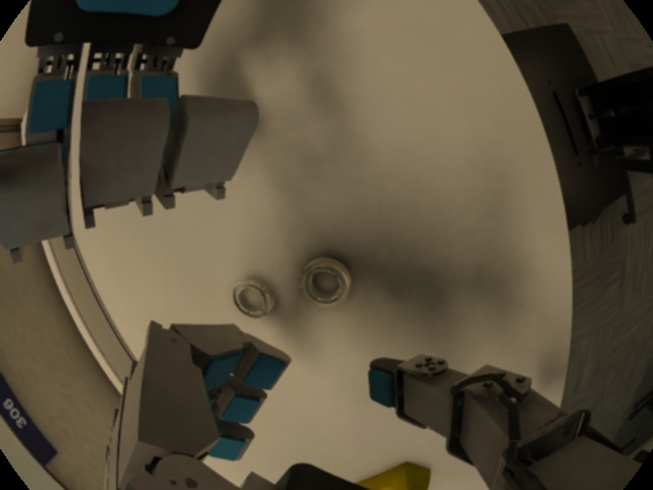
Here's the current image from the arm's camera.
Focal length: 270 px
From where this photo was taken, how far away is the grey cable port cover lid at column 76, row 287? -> About 31.2 centimetres
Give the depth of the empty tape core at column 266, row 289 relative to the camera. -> About 22.6 centimetres
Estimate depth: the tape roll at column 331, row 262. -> About 20.8 centimetres
